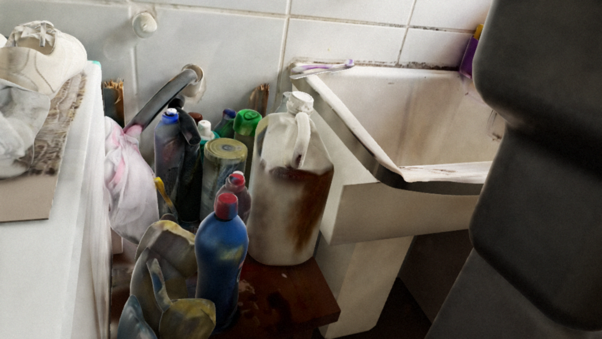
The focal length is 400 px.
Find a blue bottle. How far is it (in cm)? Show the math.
Pixel: (216, 238)
Edge pixels: (196, 258), (245, 258)
Span in the image = 245 - 196 = 49 px
True span ≈ 7.0 cm
Depth = focal length · true span / span in the image = 400 · 7.0 / 49 = 57.1 cm
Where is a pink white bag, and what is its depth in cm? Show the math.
Pixel: (129, 186)
Edge pixels: (125, 134), (135, 244)
Span in the image = √((135 - 125)² + (244 - 134)²) = 110 px
True span ≈ 20.7 cm
Depth = focal length · true span / span in the image = 400 · 20.7 / 110 = 75.3 cm
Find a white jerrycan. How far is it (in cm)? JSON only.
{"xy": [297, 151], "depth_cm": 65.5}
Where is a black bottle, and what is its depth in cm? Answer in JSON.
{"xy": [189, 189], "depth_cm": 79.7}
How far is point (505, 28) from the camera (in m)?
0.30
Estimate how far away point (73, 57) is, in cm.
60.7
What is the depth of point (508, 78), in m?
0.30
